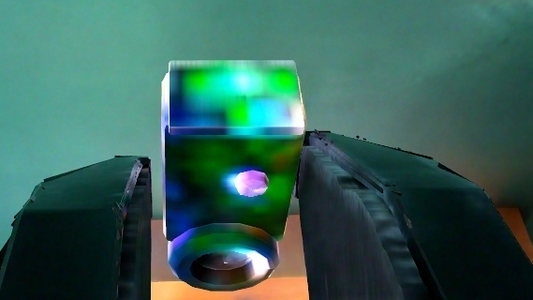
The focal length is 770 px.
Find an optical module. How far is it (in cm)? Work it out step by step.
Position in the image: (230, 143)
Endpoints: (162, 175), (296, 175)
Size in the image = 296 - 162 = 134 px
Real size: about 1.3 cm
Depth = focal length * real size / size in the image = 770 * 1.3 / 134 = 7.5 cm
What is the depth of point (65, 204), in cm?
5.0
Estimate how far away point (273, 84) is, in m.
0.069
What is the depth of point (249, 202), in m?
0.076
